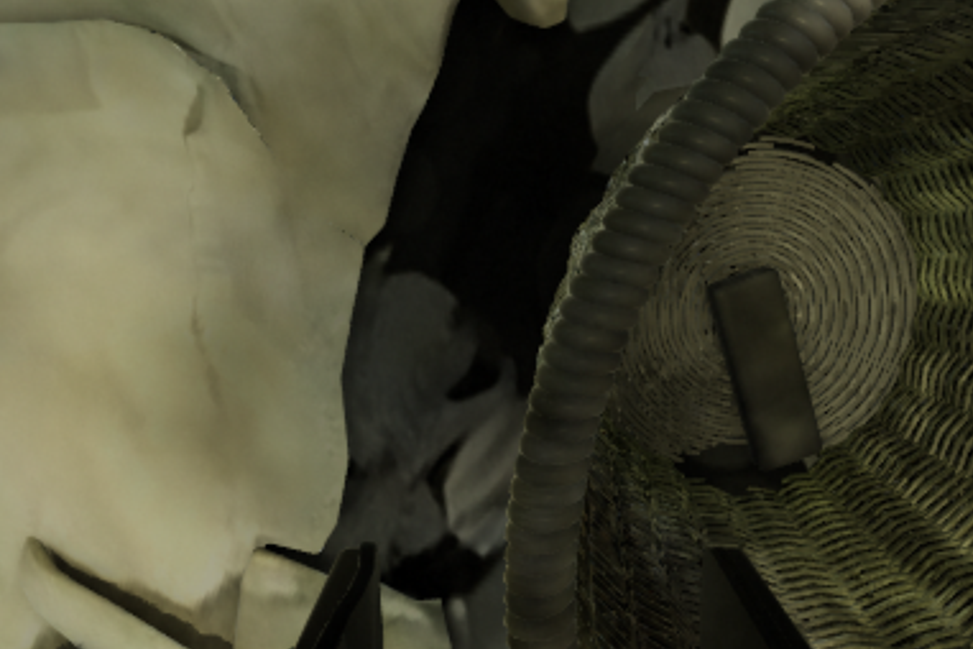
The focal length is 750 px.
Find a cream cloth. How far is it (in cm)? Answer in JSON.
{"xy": [169, 3], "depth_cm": 29.6}
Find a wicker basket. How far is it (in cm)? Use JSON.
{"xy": [606, 555], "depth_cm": 26.3}
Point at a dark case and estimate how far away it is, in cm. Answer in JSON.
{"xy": [780, 384], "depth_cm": 38.0}
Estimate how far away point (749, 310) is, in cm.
37.1
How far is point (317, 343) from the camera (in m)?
0.338
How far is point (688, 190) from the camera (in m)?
0.114
